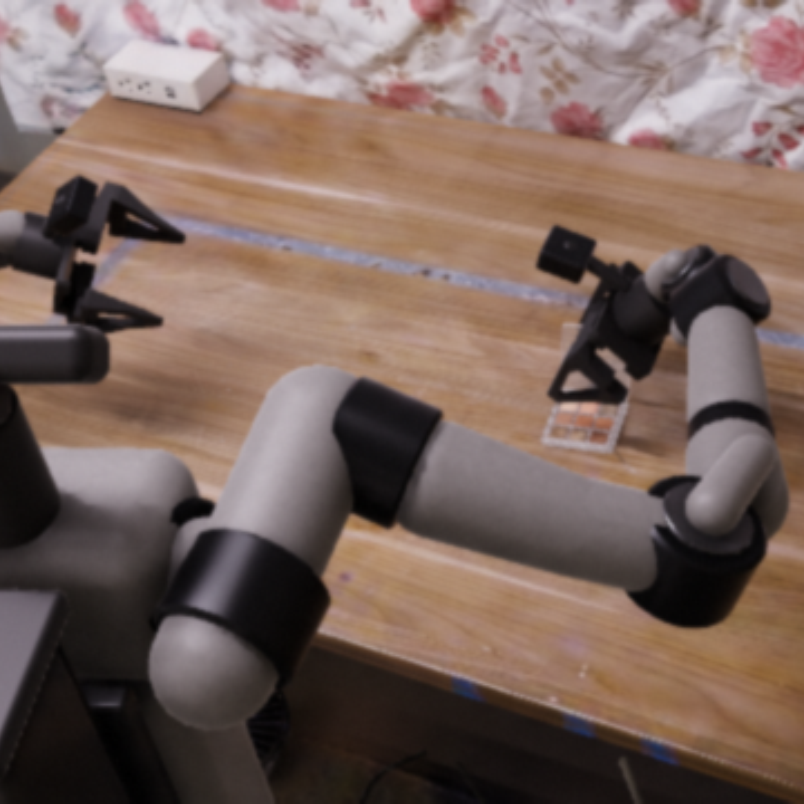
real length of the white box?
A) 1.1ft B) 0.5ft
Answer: B
